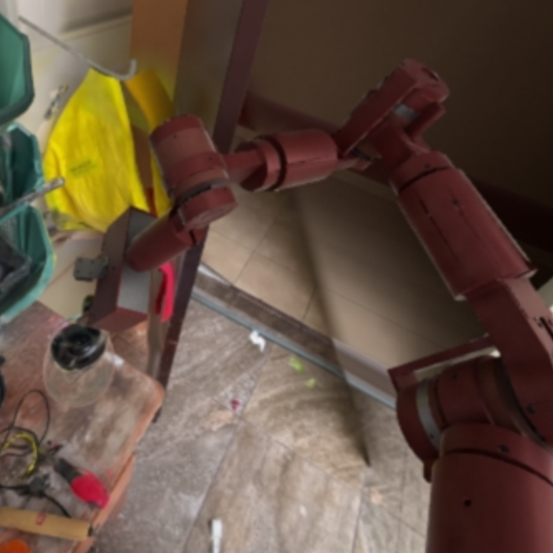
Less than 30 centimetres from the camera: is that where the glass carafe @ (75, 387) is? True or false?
false
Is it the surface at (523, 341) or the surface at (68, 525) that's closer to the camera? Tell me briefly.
The surface at (523, 341) is nearer the lens.
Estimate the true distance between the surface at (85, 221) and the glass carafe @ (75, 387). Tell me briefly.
52 centimetres or so.
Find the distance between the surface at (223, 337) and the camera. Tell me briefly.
It's roughly 184 centimetres from the lens.
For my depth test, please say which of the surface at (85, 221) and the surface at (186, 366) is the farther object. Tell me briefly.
The surface at (186, 366), by depth.
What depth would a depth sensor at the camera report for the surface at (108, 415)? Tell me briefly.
Around 71 centimetres.
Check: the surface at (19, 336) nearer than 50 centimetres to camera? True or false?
false
